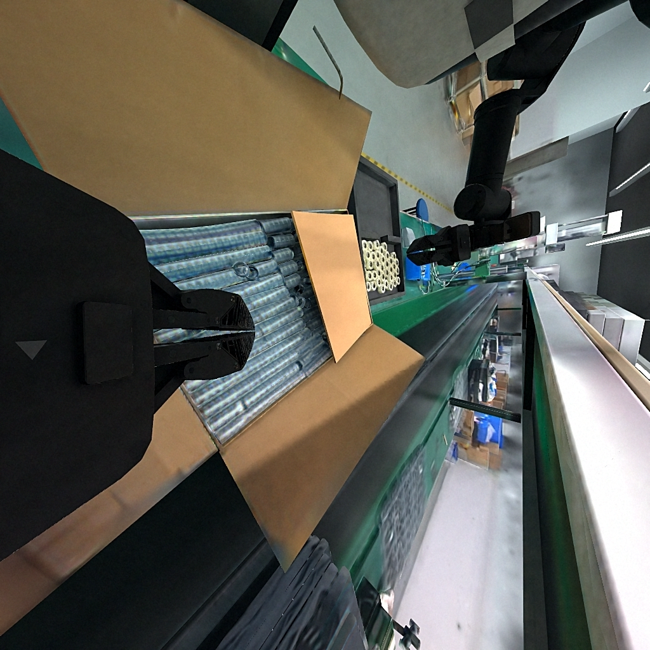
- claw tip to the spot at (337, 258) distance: 20.9 cm.
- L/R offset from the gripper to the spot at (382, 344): Right by 17.3 cm.
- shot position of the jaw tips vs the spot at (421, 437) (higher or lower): Higher.
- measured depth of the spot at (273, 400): 27.0 cm.
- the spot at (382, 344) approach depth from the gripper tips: 21.5 cm.
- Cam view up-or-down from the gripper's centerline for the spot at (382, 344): Down.
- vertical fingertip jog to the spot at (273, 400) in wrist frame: Down by 9.8 cm.
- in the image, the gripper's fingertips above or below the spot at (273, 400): Above.
